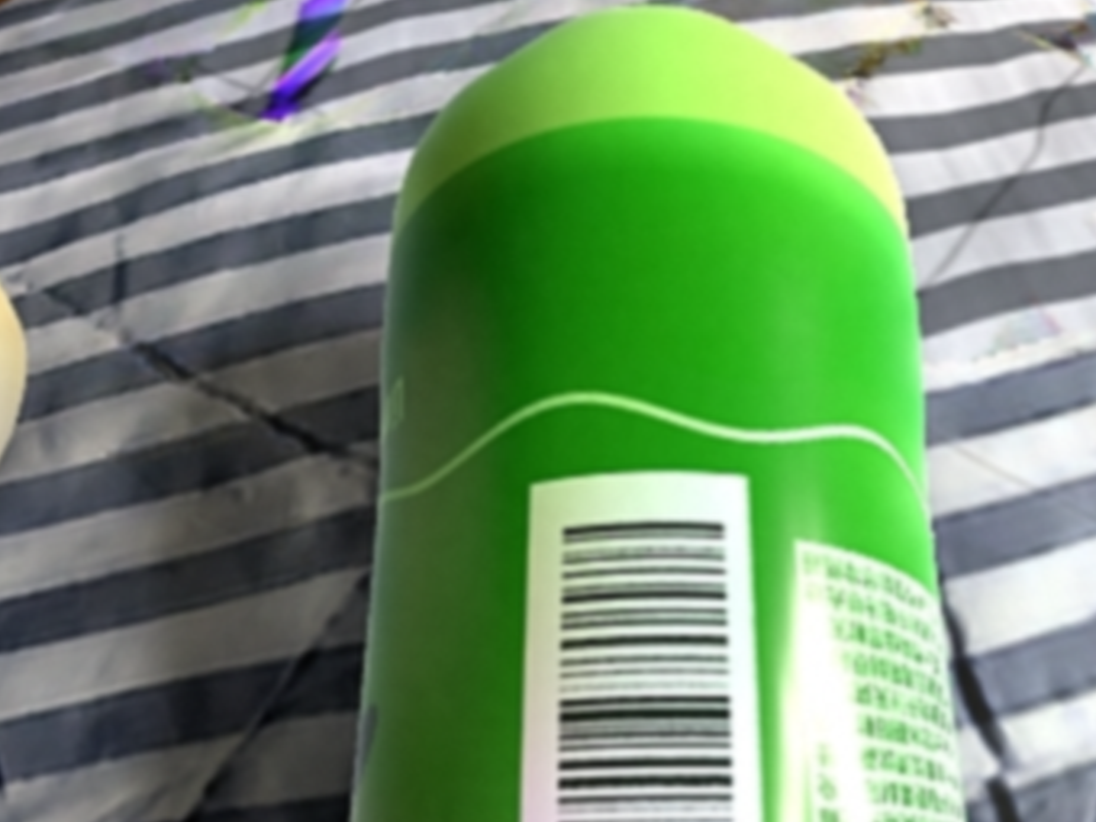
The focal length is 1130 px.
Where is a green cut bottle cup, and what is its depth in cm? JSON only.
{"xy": [659, 485], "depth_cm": 9.4}
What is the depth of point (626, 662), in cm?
8.7
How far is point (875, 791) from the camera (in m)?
0.086
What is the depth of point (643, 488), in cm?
9.4
